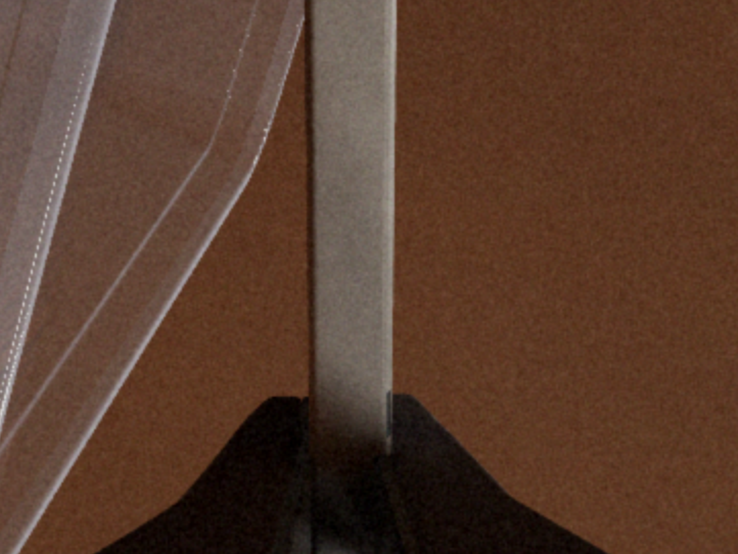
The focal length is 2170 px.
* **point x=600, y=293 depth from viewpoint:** 0.978 metres
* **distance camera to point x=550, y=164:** 0.963 metres
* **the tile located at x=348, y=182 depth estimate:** 0.148 metres
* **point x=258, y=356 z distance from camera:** 1.011 metres
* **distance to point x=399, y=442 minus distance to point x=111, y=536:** -0.889 metres
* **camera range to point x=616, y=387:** 0.991 metres
